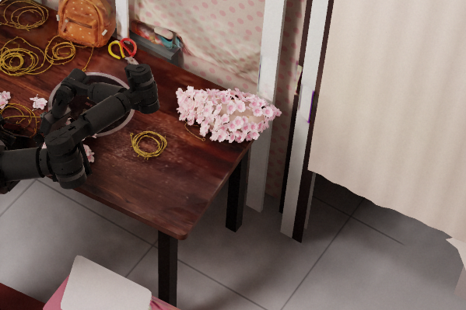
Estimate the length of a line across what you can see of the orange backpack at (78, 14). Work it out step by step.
Actual size ~ 22.2 cm
Edge pixels: (58, 8), (115, 26)
Size in the image = sqrt((115 - 58)**2 + (26 - 8)**2) = 60 px
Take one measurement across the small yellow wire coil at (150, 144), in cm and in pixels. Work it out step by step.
Actual size ~ 13.0 cm
Edge pixels: (130, 146), (167, 144)
Size in the image = sqrt((167 - 130)**2 + (146 - 144)**2) = 37 px
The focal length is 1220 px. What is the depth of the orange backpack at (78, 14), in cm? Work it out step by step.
Depth = focal length * actual size / size in the image = 1220 * 22.2 / 60 = 451.4 cm
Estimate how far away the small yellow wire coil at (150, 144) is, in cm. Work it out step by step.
Depth = focal length * actual size / size in the image = 1220 * 13.0 / 37 = 428.6 cm
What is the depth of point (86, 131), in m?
3.647
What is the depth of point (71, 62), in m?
4.563
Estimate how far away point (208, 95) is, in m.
4.462
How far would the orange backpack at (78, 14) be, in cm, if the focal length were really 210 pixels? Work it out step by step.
Depth = focal length * actual size / size in the image = 210 * 22.2 / 60 = 77.7 cm
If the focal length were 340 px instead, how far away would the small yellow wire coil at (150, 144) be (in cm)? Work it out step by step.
Depth = focal length * actual size / size in the image = 340 * 13.0 / 37 = 119.5 cm
